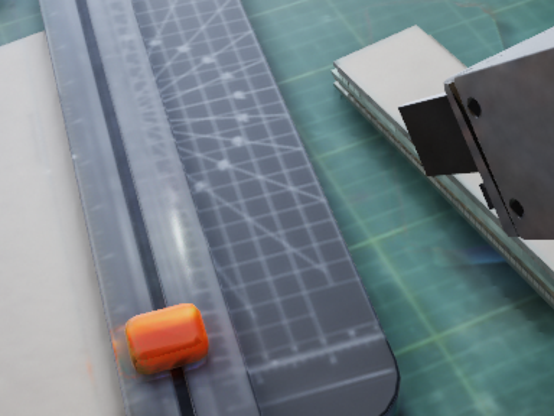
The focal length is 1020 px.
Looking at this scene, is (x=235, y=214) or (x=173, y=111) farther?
(x=173, y=111)

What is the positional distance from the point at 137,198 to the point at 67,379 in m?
0.077

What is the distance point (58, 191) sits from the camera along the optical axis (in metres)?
0.418

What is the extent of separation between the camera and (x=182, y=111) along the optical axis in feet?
1.414

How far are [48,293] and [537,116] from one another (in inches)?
8.66

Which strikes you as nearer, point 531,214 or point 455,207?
point 531,214

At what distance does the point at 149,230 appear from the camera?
1.257 feet

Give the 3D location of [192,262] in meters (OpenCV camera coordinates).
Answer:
(-0.031, 0.020, 0.372)

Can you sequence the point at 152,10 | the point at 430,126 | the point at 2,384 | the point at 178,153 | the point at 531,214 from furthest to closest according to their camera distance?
the point at 152,10 → the point at 178,153 → the point at 2,384 → the point at 430,126 → the point at 531,214

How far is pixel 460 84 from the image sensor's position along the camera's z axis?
0.245m

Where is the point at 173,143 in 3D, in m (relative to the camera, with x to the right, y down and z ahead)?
(-0.042, -0.026, 0.413)

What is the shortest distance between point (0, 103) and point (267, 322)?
17.7cm

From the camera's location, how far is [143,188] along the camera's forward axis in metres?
0.398

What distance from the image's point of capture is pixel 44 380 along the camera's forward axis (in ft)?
1.170

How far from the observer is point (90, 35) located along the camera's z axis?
0.469 metres

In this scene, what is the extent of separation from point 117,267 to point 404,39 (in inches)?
6.39

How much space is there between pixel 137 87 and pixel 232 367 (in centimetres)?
14.9

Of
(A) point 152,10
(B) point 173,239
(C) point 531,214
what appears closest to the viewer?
(C) point 531,214

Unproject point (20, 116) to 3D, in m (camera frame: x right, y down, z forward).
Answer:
(-0.112, -0.040, 0.449)

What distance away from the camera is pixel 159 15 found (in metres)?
0.476

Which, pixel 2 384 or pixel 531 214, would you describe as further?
pixel 2 384

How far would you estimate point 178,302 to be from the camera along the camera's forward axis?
0.360m

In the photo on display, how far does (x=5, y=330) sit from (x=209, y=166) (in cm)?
10.1
